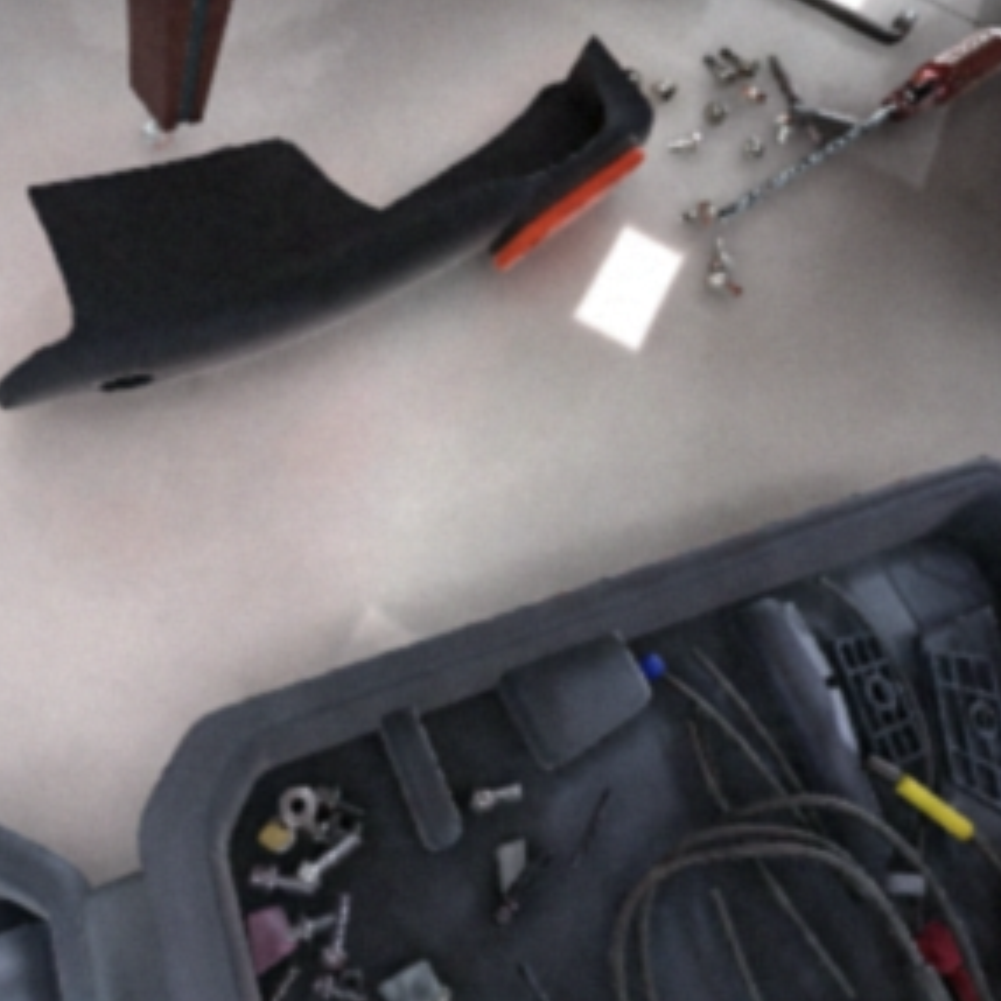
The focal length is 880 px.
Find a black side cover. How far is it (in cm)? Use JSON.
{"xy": [155, 316], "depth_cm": 27.3}
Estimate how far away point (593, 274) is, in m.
0.39
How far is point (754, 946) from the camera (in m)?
0.26
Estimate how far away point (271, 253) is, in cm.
29.0
